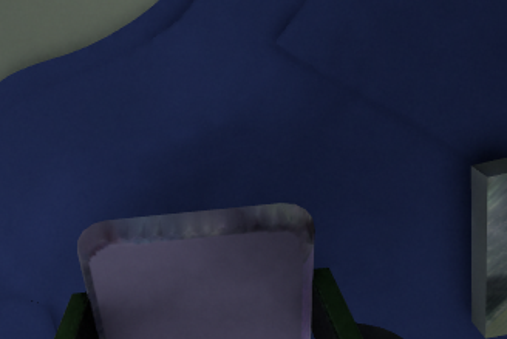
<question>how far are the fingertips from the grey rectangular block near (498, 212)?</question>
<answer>0.157 m</answer>
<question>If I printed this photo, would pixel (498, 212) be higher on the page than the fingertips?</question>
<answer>yes</answer>
